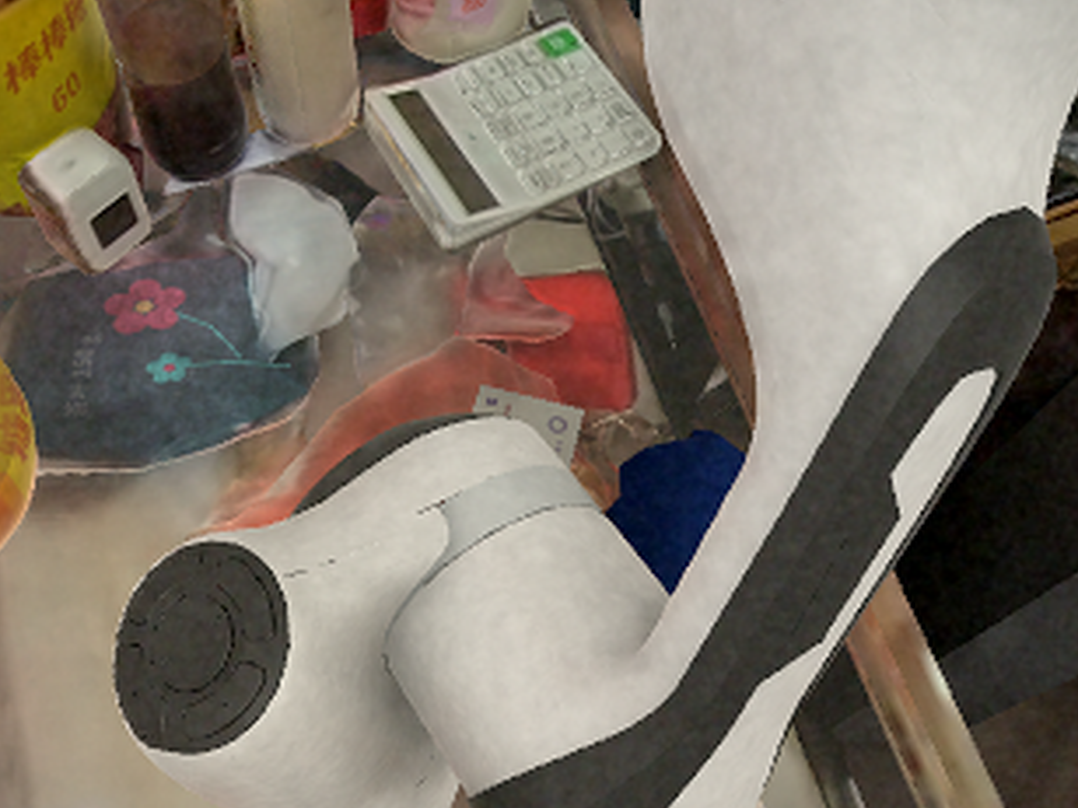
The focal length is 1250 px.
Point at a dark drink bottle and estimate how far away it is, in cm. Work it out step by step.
Position in the image: (187, 36)
Edges: (116, 55), (223, 31)
Size in pixels = sqrt((223 - 116)^2 + (55 - 31)^2) = 110 px
True size ≈ 6.3 cm
Distance from the camera = focal length * true size / size in pixels = 1250 * 6.3 / 110 = 71.6 cm
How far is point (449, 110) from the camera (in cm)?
80.9
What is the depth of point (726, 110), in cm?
30.4
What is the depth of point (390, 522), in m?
0.417
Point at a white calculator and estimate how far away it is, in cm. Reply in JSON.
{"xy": [579, 124], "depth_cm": 80.4}
